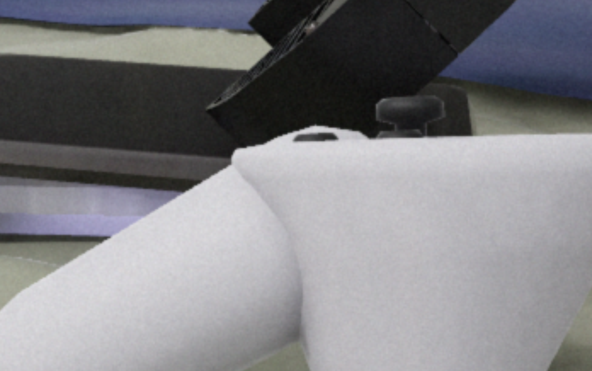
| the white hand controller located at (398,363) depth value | 8.6 inches |
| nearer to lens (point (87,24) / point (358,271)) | point (358,271) |
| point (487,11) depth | 11.2 inches |
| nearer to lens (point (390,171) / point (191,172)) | point (390,171) |
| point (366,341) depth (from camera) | 8.6 inches |
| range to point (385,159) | 8.1 inches |
